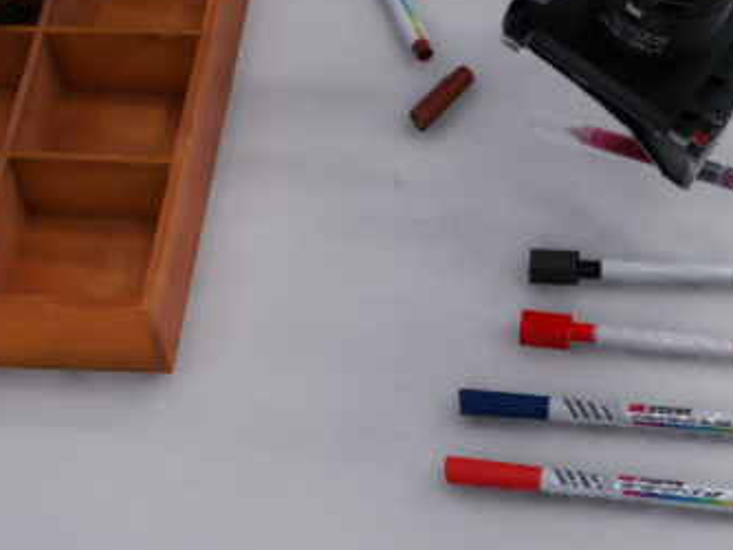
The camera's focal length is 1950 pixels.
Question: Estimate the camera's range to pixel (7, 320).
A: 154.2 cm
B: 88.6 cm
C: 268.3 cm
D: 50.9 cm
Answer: B

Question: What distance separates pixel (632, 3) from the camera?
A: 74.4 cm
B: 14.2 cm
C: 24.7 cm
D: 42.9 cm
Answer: A

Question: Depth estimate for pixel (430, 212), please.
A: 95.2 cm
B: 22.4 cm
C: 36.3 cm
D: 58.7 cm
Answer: A

